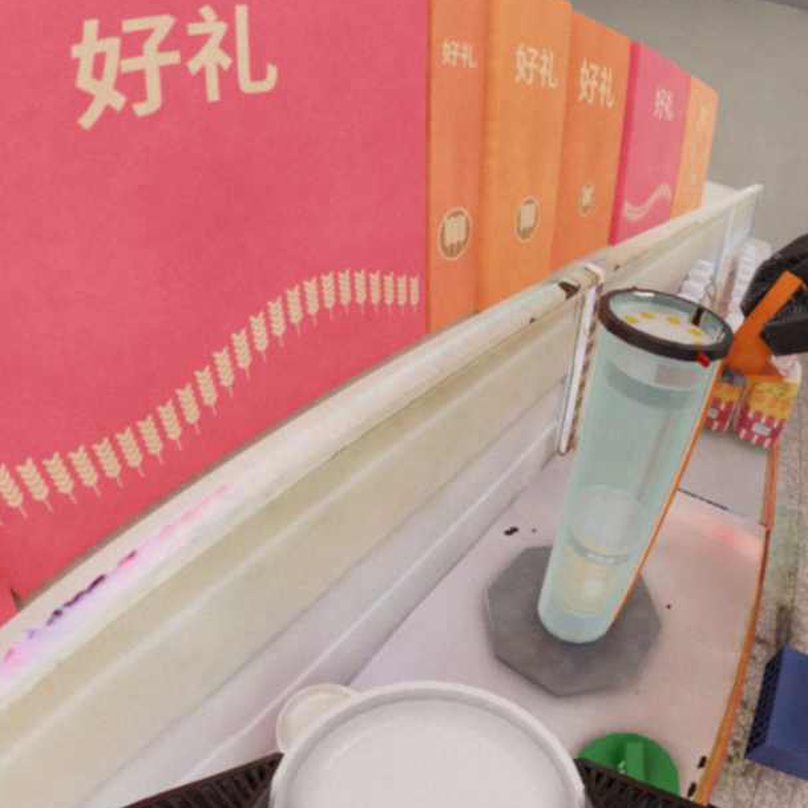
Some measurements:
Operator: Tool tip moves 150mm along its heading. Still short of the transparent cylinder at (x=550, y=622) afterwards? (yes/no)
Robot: Yes.
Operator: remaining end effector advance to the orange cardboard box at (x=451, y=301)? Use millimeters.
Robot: 334
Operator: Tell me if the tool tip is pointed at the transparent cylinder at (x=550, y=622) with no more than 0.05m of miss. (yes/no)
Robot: No.
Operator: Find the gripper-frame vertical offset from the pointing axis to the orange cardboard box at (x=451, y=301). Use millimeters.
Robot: up 252
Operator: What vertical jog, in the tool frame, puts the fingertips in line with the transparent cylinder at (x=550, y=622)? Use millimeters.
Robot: down 36
